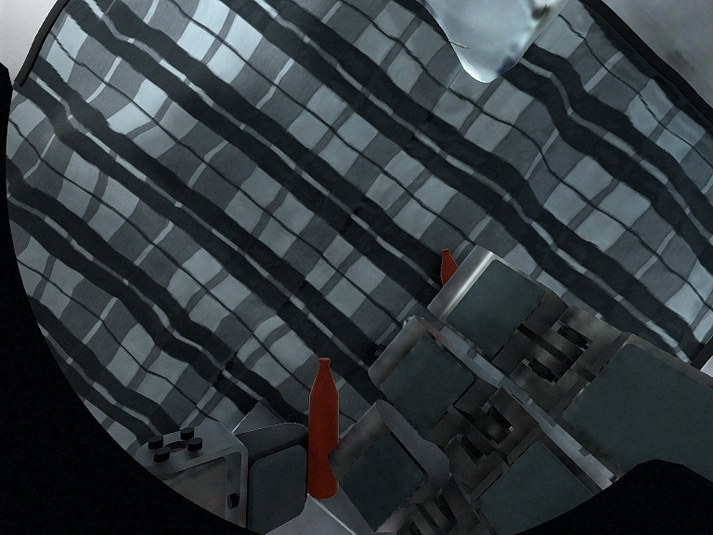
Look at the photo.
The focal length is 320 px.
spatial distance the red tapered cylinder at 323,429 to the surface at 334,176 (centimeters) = 13.0
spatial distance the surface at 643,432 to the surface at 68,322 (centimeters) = 26.9
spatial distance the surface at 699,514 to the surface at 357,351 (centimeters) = 16.5
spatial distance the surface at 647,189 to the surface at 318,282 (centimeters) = 18.5
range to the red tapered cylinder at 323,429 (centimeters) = 10.8
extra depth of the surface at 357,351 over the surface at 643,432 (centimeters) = 11.2
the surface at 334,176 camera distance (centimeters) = 18.1
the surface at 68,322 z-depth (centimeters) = 19.4
